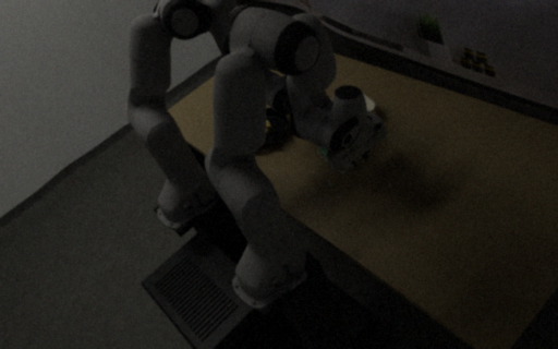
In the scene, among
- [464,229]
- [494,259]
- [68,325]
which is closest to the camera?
[494,259]

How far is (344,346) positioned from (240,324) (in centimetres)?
47.0

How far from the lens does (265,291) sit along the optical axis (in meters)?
1.218

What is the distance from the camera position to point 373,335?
186.0cm

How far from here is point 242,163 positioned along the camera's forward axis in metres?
1.043

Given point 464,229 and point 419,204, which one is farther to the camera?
point 419,204

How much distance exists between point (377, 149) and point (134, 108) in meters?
0.757

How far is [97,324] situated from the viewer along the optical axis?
2317mm

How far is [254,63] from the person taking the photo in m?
0.896

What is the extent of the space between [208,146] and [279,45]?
38.26 inches

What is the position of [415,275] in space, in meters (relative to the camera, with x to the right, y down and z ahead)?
(0.342, 0.252, 1.168)

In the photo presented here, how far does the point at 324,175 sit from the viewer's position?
1.500 metres

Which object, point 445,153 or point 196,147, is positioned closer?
point 445,153

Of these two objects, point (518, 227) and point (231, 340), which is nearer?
point (518, 227)

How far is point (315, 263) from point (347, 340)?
0.501 m

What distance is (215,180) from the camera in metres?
1.060

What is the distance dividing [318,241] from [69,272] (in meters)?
1.440

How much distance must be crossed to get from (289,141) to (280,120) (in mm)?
126

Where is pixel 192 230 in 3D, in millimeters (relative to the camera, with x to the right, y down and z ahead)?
(-474, 307, 2558)

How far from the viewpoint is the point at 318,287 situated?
1.347m

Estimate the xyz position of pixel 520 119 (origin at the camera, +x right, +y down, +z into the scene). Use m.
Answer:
(0.728, -0.166, 1.410)

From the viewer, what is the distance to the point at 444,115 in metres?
1.520

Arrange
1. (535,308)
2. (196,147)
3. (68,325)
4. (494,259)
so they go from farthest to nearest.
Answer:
1. (68,325)
2. (196,147)
3. (494,259)
4. (535,308)
